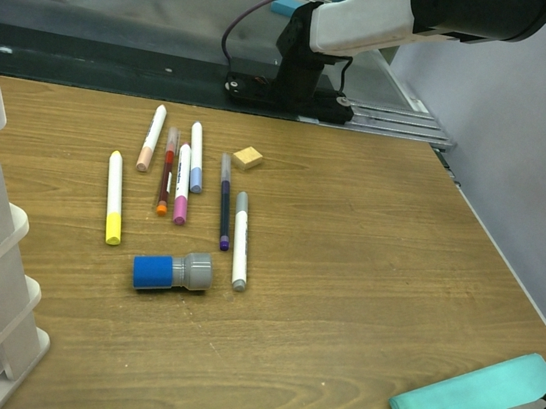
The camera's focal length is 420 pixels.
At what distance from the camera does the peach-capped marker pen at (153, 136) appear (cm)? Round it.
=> 49 cm
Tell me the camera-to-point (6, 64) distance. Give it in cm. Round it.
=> 52 cm
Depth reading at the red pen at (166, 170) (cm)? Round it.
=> 46 cm
